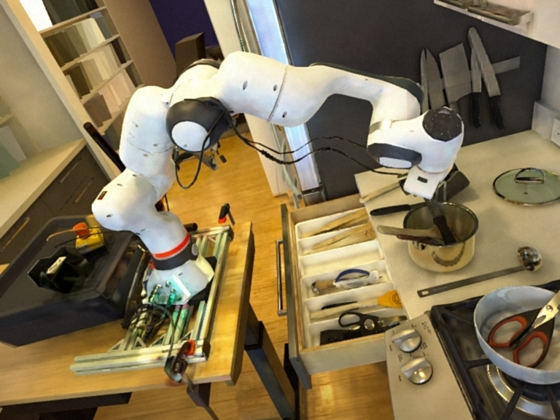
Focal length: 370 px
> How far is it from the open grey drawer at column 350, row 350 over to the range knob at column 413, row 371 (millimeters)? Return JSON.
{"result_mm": 234}
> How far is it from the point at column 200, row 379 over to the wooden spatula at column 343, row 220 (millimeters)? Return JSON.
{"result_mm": 743}
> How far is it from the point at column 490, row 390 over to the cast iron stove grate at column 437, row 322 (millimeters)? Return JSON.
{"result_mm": 149}
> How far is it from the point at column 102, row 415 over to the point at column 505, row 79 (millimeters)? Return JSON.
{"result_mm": 2334}
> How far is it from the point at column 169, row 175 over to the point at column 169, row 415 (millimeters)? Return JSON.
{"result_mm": 1450}
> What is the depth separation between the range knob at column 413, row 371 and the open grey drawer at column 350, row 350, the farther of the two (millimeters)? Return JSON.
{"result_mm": 215}
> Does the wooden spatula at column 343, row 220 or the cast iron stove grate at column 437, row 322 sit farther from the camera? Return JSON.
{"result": "wooden spatula"}
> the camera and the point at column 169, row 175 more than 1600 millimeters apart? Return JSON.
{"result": false}
